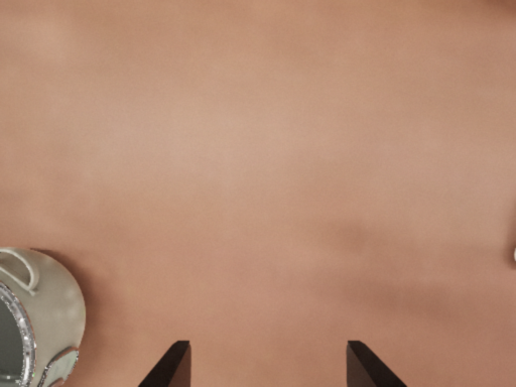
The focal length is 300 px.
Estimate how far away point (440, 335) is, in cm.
51.8
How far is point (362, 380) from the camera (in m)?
0.112
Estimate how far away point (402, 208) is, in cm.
51.7
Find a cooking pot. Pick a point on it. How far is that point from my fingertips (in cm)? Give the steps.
Where the fingertips would meet: pixel (268, 357), depth ≈ 13.9 cm
Cooking pot: pixel (55, 325), depth ≈ 44.5 cm
Forward = object depth - fingertip depth = 44.5 - 13.9 = 30.6 cm
Right of the fingertips ≈ -30.6 cm
Down from the fingertips ≈ 11.9 cm
Distance = √(forward² + right² + down²) = √(30.6² + (-30.6)² + 11.9²) = 44.9 cm
